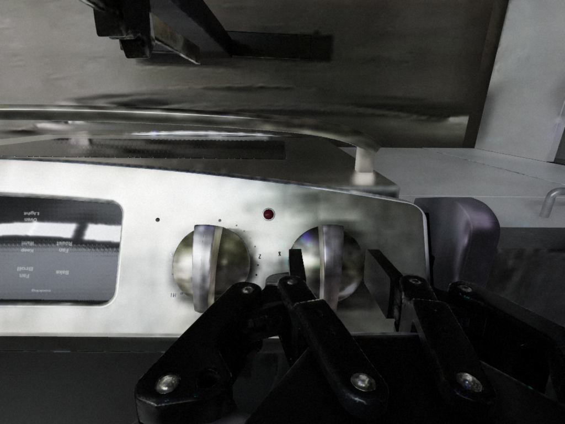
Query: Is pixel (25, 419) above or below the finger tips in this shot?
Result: below
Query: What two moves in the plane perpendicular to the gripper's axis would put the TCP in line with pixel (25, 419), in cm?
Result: 23.6 left; 14.5 down
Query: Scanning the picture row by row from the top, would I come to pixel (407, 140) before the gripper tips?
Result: yes
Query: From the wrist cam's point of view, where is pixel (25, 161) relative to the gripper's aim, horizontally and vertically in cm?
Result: 22.0 left; 5.6 up
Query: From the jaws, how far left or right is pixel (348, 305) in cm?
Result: 1.7 right
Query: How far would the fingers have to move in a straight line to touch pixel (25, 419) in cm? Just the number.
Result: 27.8
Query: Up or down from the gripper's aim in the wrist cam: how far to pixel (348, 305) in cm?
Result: 4.0 down
